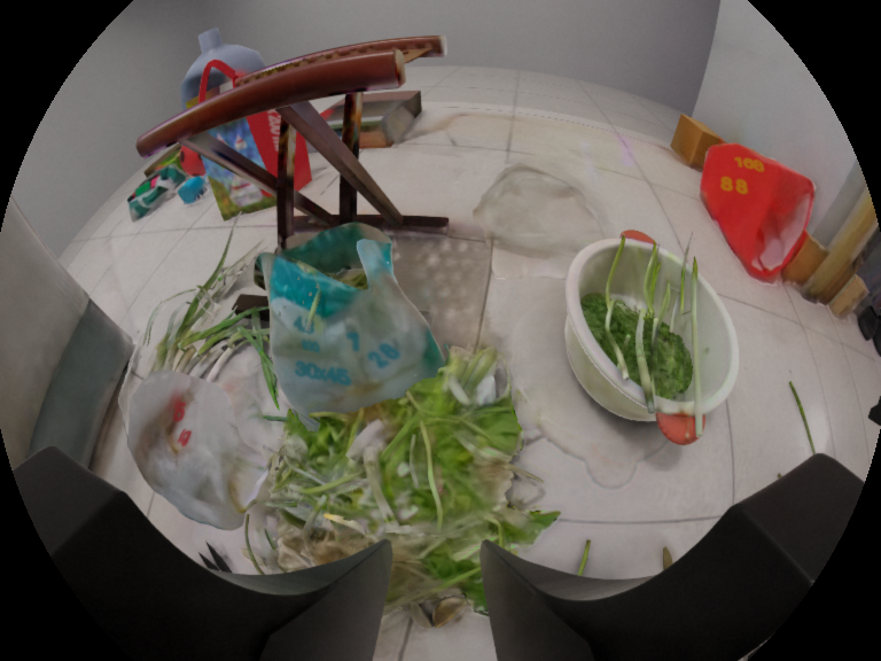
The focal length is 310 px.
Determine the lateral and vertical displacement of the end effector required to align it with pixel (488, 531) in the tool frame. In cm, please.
Right 4.9 cm / down 15.1 cm.

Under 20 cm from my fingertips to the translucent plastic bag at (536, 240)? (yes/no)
No.

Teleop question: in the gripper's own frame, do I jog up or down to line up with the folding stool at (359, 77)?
Up.

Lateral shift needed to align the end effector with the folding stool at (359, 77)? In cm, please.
Left 5.2 cm.

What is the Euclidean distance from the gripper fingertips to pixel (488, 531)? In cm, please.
20.2 cm.

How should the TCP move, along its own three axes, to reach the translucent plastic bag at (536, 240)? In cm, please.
Right 14.7 cm / up 12.8 cm / forward 38.6 cm.

